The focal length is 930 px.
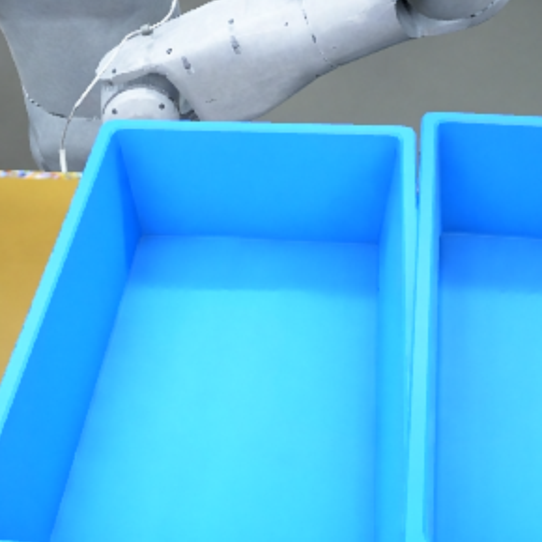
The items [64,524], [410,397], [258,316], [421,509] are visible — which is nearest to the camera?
[421,509]

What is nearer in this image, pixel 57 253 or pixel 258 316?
pixel 57 253

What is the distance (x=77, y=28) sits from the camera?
3.396 ft

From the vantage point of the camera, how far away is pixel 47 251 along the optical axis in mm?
577

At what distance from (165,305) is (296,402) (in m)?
0.08

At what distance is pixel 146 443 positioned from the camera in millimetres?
343

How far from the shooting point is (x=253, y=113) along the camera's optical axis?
847 mm

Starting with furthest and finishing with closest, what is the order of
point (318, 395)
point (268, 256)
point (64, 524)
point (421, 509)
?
point (268, 256) > point (318, 395) > point (64, 524) > point (421, 509)

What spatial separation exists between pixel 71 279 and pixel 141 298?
60 millimetres

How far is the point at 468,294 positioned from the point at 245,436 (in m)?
0.11

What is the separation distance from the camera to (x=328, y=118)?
8.752 ft

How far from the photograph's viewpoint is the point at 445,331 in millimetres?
376

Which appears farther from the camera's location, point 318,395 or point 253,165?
point 253,165

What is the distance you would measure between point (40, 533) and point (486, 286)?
8.06 inches

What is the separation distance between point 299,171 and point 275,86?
1.441 feet

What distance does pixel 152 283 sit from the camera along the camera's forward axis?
1.326 ft

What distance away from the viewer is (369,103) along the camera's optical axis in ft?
8.91

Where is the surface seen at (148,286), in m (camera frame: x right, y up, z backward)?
(-0.053, -0.007, -0.402)

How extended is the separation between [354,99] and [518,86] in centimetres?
48.2

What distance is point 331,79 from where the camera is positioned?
281.6 cm

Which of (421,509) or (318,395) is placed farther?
(318,395)

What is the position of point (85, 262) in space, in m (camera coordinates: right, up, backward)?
(-0.072, 0.003, -0.355)

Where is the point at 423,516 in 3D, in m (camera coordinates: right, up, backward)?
(0.041, -0.066, -0.253)
